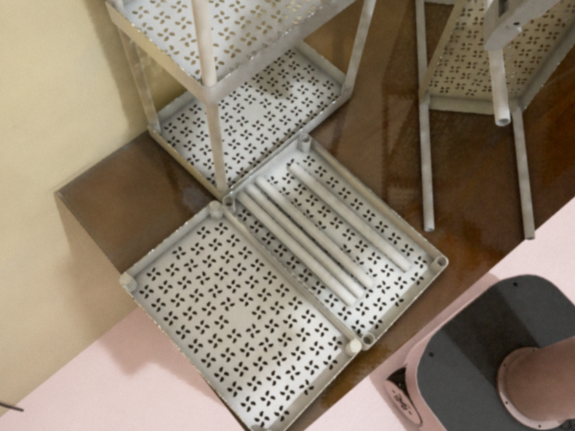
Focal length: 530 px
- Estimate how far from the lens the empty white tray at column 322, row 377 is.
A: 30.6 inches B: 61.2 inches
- A
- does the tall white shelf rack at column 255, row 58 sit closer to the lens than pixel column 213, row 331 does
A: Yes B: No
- A
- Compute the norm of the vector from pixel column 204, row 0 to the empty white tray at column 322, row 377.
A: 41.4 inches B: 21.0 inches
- B
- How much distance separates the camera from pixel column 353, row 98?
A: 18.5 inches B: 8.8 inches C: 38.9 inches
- C
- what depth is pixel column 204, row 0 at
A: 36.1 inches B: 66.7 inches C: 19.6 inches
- C
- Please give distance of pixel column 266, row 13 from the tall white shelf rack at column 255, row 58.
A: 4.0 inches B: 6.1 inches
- A
